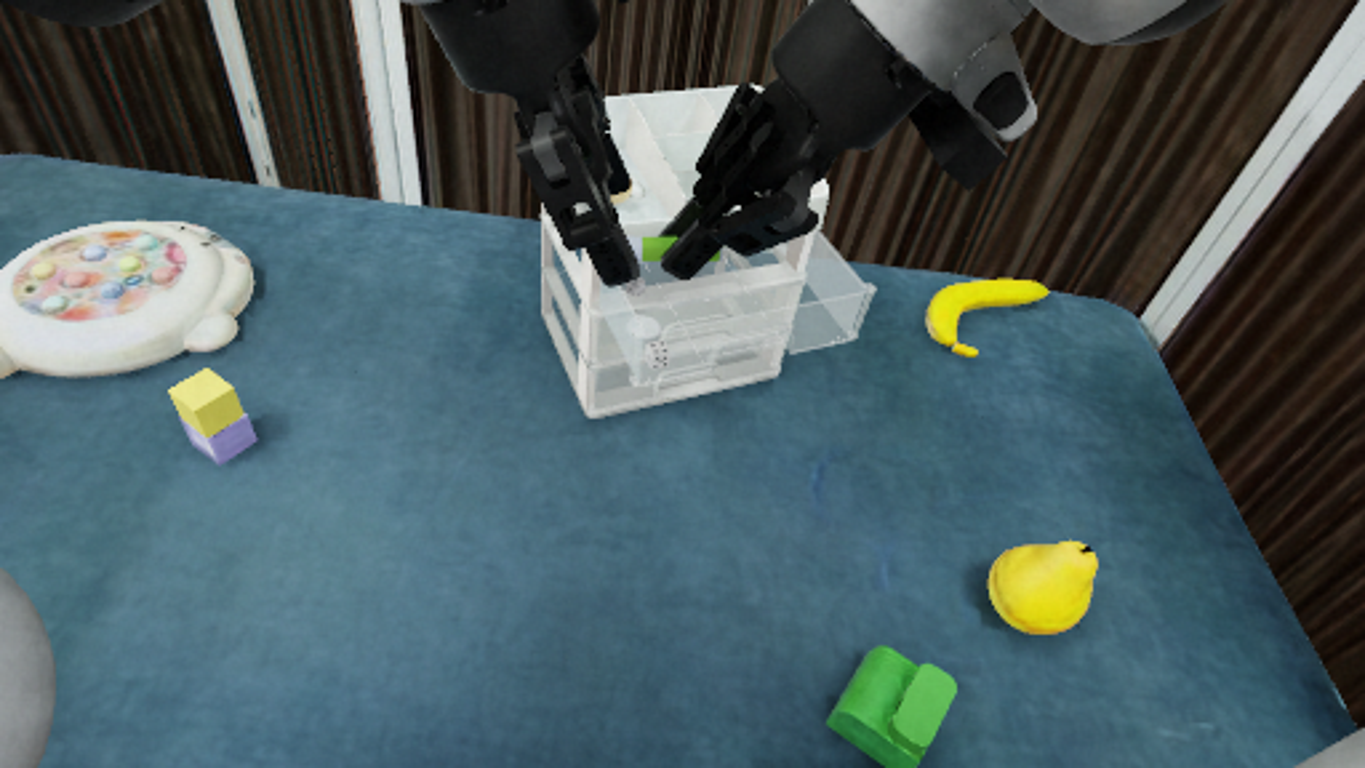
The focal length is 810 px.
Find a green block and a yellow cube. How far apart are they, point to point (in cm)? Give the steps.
Green block: at (897, 702), depth ~ 57.1 cm
Yellow cube: at (222, 409), depth ~ 66.0 cm
Difference in the image plane ~ 56.3 cm
Depth difference = 66.0 - 57.1 = 8.9 cm
Total distance = sqrt(difference in the image plane**2 + depth difference**2) = sqrt(56.3**2 + 8.9**2) = 57.0 cm
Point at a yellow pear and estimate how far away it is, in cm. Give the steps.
Position in the image: (1035, 588)
Edges: (1043, 544), (1043, 634)
Size in the image = 634 - 544 = 90 px
Actual size ~ 7.1 cm
Depth = focal length * actual size / size in the image = 810 * 7.1 / 90 = 63.9 cm
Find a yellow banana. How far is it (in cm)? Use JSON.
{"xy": [1009, 292], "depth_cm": 95.0}
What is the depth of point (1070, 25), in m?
0.30
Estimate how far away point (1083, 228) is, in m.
0.99
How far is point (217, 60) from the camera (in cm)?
125.8
